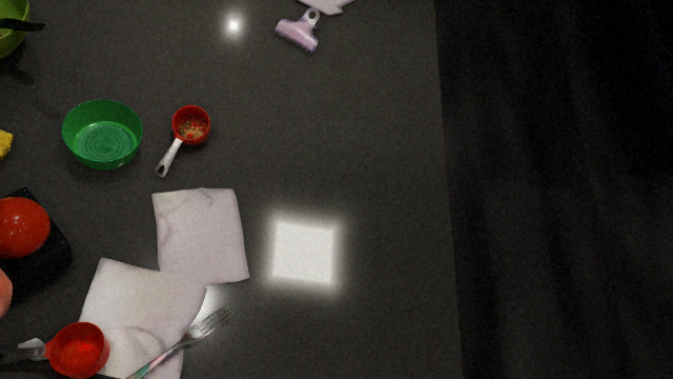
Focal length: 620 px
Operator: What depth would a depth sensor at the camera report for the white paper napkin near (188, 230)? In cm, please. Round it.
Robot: 98
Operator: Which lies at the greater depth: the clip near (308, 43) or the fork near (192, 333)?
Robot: clip
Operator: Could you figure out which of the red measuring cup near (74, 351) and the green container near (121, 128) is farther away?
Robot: green container
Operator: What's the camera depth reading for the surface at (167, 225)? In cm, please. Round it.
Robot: 97
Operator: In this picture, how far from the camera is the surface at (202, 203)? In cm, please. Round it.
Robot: 101
